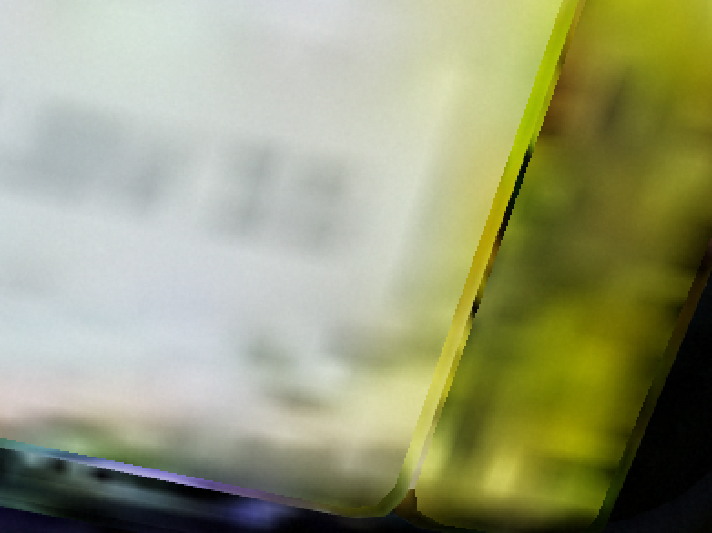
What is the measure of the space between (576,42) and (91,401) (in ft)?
0.07

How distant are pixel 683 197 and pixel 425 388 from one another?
1.2cm

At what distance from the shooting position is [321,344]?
0.08m

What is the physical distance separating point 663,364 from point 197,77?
2.1 centimetres

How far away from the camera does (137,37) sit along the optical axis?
73 mm

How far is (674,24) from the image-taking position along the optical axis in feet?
0.25

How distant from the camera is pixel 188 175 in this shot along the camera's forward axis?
7.6cm

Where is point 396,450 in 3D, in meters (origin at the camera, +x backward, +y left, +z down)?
(-0.083, -0.001, 0.007)

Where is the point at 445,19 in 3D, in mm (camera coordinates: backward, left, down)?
(-74, -3, -8)

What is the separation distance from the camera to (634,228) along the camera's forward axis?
3.10 inches

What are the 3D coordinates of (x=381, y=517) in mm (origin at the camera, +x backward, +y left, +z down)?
(-88, -1, 10)

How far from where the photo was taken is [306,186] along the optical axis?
0.251 ft

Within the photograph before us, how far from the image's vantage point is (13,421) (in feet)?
0.27

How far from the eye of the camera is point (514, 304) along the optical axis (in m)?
0.08

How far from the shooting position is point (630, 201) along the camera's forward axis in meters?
0.08
